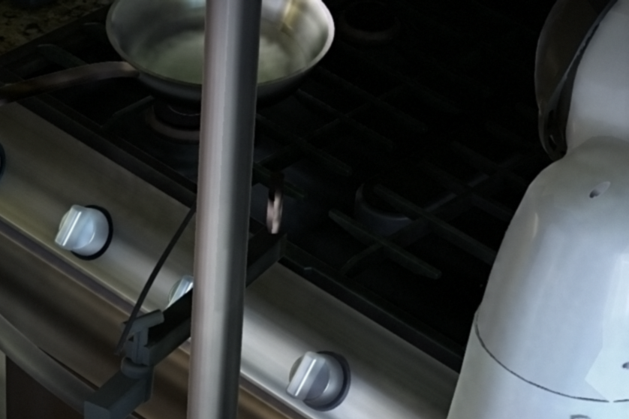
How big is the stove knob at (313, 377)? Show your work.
Real span ≈ 4.4 cm
Edge pixels: (290, 372), (342, 385)
Span in pixels = sqrt((342 - 290)^2 + (385 - 372)^2) = 54 px
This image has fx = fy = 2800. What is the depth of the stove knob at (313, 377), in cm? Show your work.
Distance = focal length * real span / span in pixels = 2800 * 4.4 / 54 = 228.1 cm
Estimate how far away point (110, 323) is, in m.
2.470
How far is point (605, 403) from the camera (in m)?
1.451
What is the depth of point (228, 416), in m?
1.757
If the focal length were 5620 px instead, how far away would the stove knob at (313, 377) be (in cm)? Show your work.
Distance = focal length * real span / span in pixels = 5620 * 4.4 / 54 = 457.9 cm
